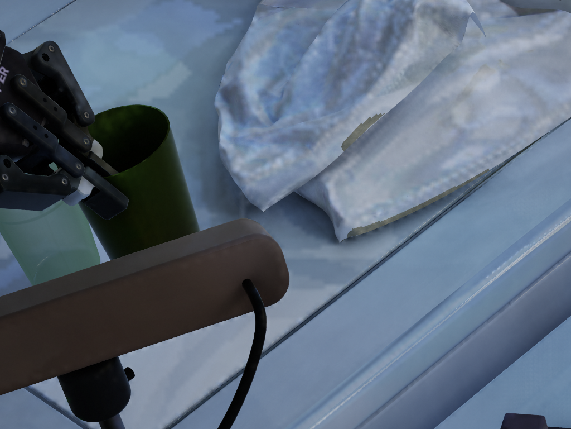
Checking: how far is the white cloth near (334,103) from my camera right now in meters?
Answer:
roughly 1.50 meters
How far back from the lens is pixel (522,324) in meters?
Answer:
roughly 1.41 meters
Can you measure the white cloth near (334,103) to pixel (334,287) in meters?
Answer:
roughly 0.16 meters
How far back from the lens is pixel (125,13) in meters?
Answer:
roughly 1.77 meters
